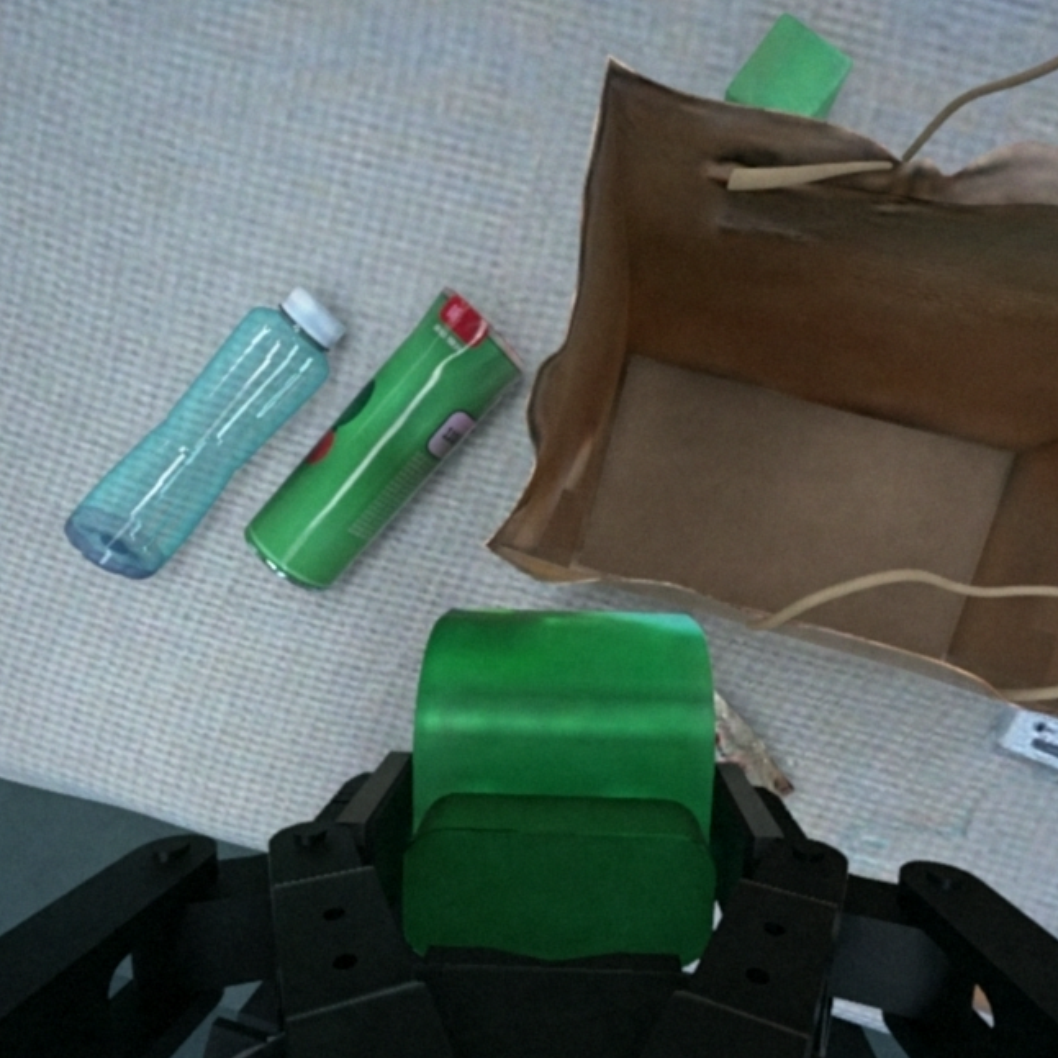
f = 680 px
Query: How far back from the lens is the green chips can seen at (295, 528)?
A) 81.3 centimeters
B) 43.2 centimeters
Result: B) 43.2 centimeters
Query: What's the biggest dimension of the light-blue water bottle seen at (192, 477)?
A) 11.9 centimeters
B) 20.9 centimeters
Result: B) 20.9 centimeters
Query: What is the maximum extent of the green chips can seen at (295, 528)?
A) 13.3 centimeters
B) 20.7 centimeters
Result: B) 20.7 centimeters
